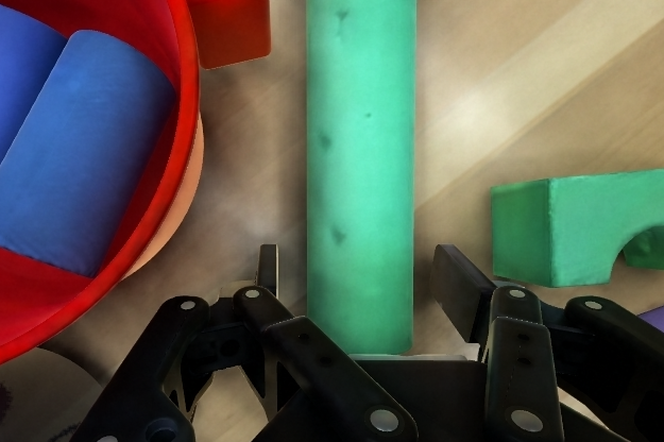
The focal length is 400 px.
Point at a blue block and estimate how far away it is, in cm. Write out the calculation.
Pixel: (111, 145)
Edge pixels: (28, 258), (127, 43)
Size in pixels = √((127 - 28)² + (258 - 43)²) = 237 px
Physical size ≈ 7.5 cm
Depth = focal length · physical size / size in pixels = 400 · 7.5 / 237 = 12.7 cm
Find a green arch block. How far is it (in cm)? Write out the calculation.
Pixel: (643, 221)
Edge pixels: (584, 175), (594, 284)
Size in pixels = √((594 - 584)² + (284 - 175)²) = 109 px
Physical size ≈ 3.7 cm
Depth = focal length · physical size / size in pixels = 400 · 3.7 / 109 = 13.6 cm
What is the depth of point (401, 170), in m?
0.136
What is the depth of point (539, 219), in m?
0.139
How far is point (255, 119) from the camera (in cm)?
16.9
